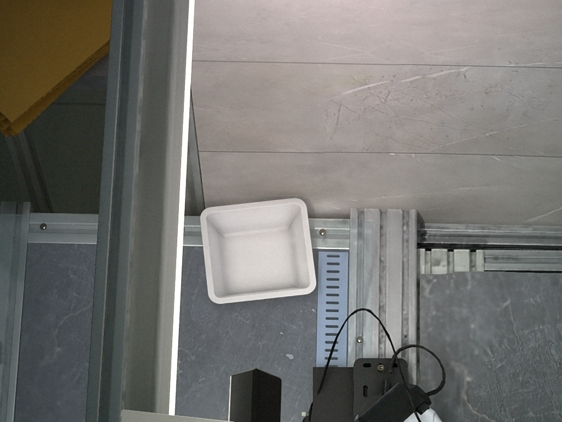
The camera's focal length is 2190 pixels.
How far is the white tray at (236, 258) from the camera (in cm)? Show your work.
Real size ≈ 14.2 cm
Edges: (204, 256), (311, 244)
Apparent size = sqrt((311 - 204)^2 + (256 - 244)^2) = 108 px
Depth = focal length * real size / apparent size = 2190 * 14.2 / 108 = 287.9 cm
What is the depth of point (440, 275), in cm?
290.9
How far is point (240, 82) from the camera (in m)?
2.609
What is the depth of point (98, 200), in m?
3.784
